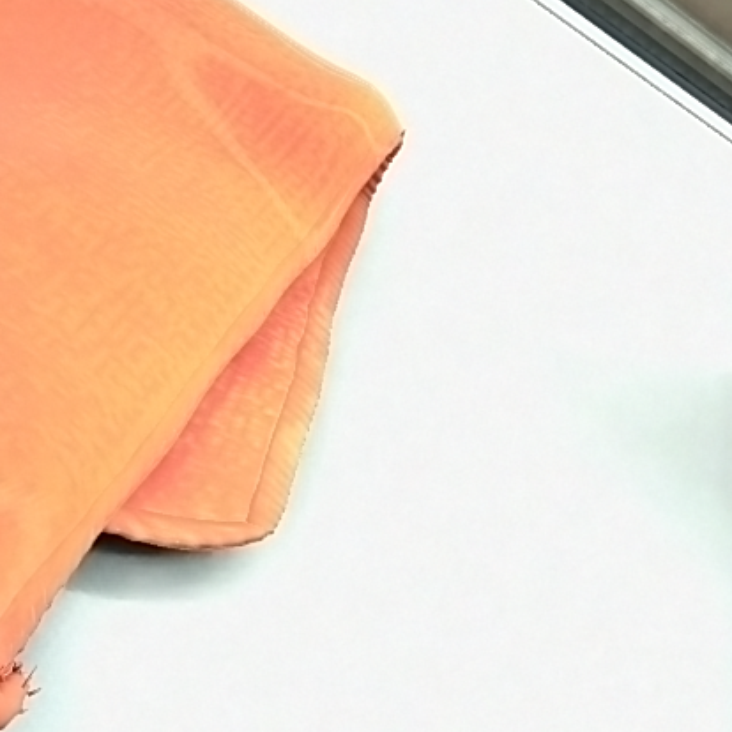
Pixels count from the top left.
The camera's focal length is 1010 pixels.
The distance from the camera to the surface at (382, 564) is 17.7 centimetres.
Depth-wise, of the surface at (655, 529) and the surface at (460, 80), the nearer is the surface at (655, 529).
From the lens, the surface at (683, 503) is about 23.9 centimetres away.
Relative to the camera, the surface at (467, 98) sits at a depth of 29.4 centimetres.
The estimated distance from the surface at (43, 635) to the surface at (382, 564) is 6.0 centimetres.
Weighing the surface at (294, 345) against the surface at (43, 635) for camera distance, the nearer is the surface at (43, 635).
